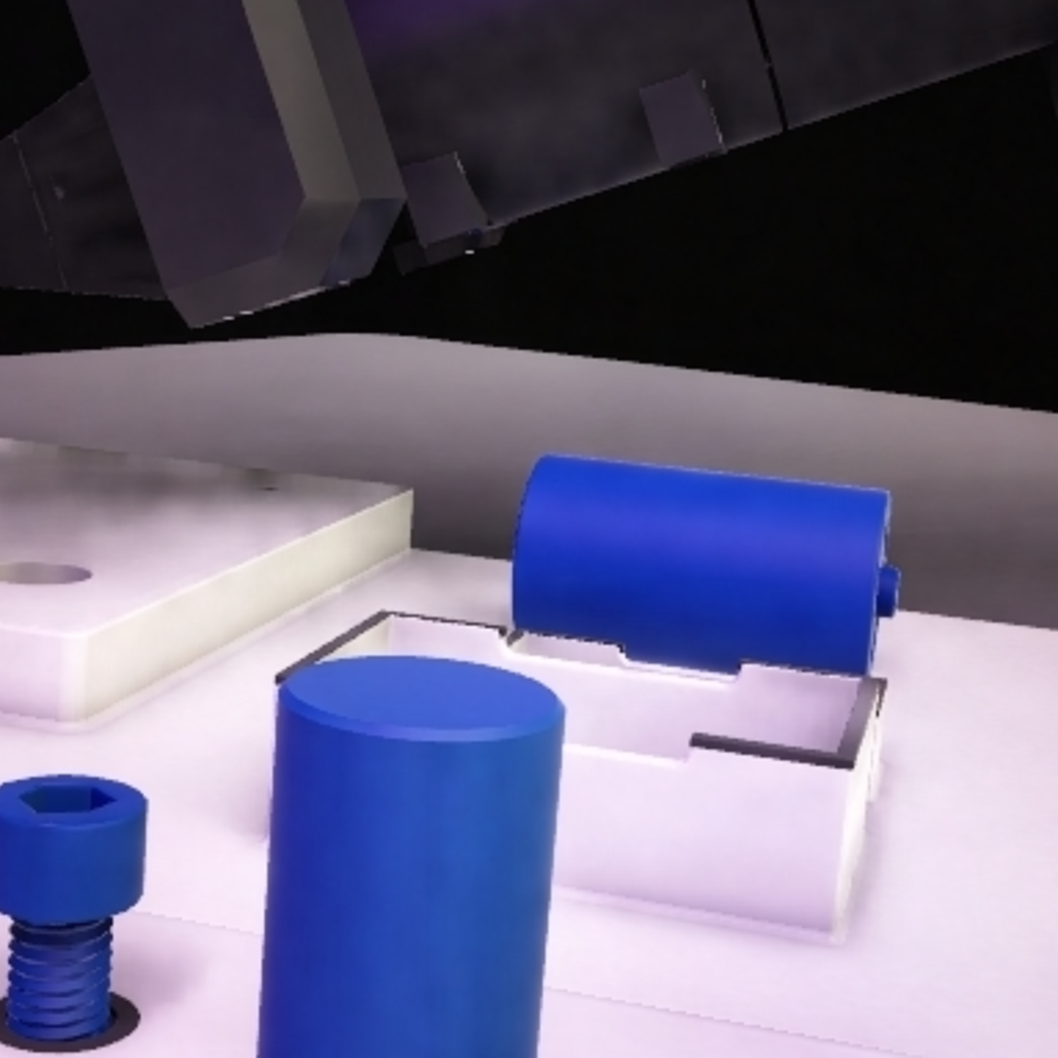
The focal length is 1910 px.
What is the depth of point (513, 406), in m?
0.730
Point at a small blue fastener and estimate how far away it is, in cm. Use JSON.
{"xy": [39, 880], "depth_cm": 14.5}
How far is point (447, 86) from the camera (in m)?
0.303
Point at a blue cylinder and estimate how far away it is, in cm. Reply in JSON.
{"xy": [365, 786], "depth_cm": 9.9}
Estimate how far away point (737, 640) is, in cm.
30.3
